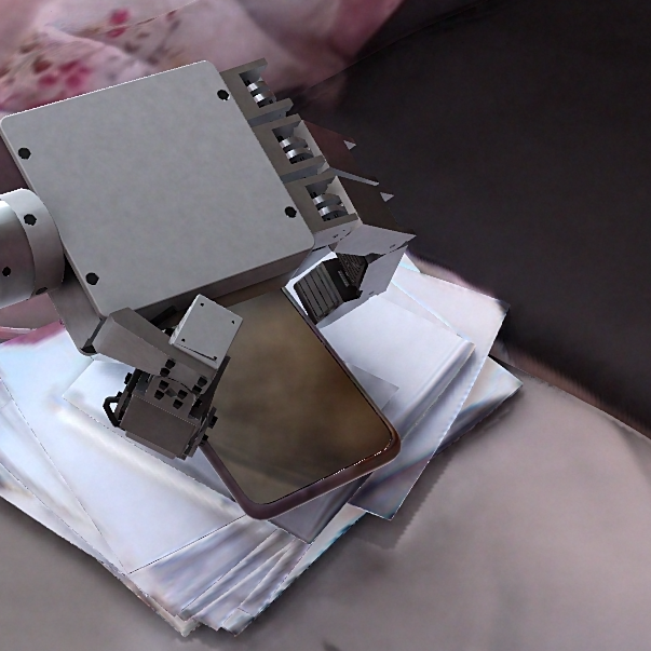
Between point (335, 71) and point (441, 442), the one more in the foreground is point (441, 442).
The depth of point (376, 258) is ninety-three centimetres.
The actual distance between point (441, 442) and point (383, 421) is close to six centimetres.
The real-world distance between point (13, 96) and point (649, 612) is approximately thirty-nine centimetres.
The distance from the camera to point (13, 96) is one hundred three centimetres.
